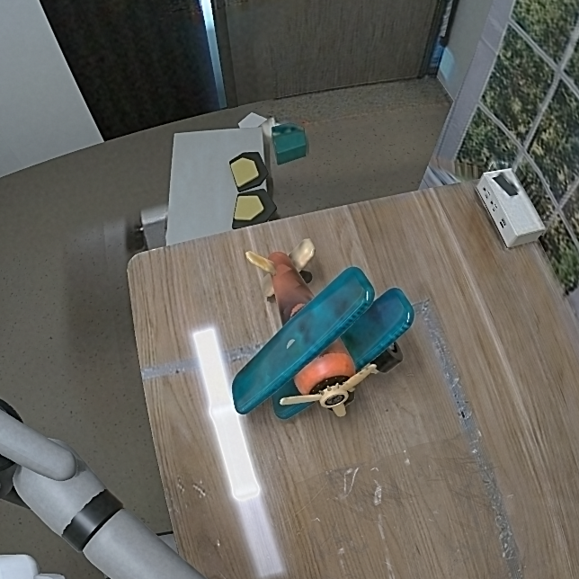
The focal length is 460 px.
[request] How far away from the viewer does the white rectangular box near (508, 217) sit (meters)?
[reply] Approximately 0.749 m
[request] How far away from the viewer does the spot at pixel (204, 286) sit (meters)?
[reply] Approximately 0.752 m
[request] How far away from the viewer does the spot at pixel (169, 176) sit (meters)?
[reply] Approximately 1.906 m
